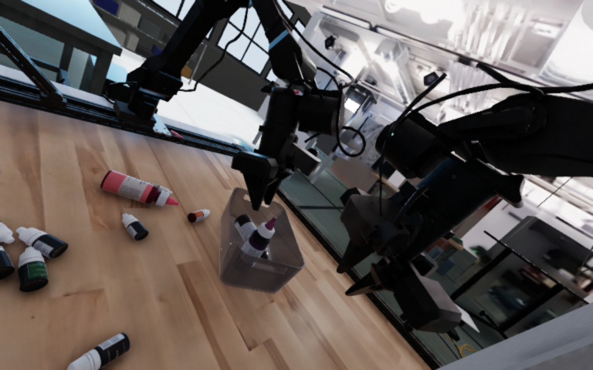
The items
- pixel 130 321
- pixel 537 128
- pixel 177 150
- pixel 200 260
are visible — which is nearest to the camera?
pixel 537 128

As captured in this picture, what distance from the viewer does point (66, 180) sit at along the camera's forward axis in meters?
0.359

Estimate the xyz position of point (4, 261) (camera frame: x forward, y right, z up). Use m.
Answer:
(0.222, -0.283, -0.074)

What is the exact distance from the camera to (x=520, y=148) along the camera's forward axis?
0.626ft

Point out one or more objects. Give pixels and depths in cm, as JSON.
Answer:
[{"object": "small dark bottle", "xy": [45, 247], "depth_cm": 25.4}, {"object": "small green-labelled bottle", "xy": [33, 281], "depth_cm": 22.5}, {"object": "pink food coloring bottle", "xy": [118, 181], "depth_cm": 37.8}]

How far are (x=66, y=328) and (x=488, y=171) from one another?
42.9cm

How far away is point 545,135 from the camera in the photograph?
0.598 ft

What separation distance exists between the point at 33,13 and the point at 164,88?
101.8 cm

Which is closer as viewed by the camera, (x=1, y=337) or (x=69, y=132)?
(x=1, y=337)

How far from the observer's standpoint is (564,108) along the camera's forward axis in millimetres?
178

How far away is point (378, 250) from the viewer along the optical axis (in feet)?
0.681

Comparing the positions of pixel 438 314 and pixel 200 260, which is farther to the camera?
pixel 200 260

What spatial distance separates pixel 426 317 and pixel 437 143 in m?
0.172

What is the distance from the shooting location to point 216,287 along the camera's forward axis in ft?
1.166

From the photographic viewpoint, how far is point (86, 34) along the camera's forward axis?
42.74 inches

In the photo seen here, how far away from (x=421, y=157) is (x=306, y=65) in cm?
23.1

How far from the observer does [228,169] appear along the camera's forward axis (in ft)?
2.395

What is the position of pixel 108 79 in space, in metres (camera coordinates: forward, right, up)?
(1.463, -1.201, 0.673)
